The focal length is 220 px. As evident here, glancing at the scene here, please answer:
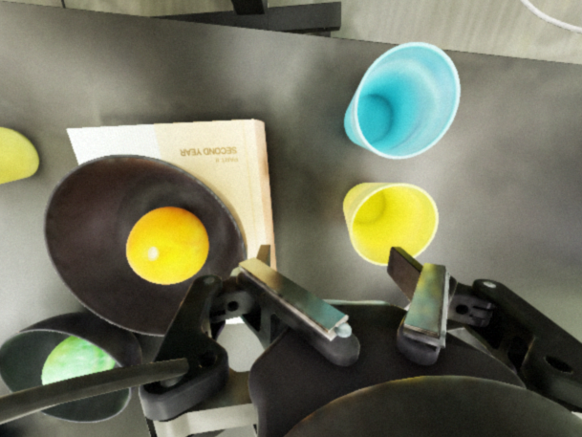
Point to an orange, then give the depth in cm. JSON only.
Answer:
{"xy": [160, 251], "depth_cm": 18.6}

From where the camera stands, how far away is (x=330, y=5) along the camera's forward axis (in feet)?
2.379

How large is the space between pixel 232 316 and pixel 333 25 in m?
0.965

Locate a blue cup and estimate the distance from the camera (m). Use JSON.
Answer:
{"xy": [425, 108], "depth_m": 0.191}

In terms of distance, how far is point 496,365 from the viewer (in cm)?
6.7

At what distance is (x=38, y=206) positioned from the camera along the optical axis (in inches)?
10.91

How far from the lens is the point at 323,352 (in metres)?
0.069

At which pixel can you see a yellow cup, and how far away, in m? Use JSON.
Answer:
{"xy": [385, 216], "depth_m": 0.266}

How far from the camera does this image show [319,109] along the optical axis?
0.789 feet

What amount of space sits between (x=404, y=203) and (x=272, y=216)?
0.504 ft

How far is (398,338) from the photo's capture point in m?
0.071

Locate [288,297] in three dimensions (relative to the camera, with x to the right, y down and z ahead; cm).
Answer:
(-0.1, 3.0, 8.2)

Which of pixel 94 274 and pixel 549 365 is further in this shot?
pixel 94 274

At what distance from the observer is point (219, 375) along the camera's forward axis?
0.062 meters

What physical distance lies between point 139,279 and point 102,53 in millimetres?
242

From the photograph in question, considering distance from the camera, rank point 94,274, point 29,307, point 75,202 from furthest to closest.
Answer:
point 29,307 → point 94,274 → point 75,202

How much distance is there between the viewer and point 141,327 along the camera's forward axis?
21.2 cm

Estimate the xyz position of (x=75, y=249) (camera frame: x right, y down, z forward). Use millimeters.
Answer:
(-201, 29, 201)

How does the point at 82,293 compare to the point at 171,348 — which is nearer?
the point at 171,348

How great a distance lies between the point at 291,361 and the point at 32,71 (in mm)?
379
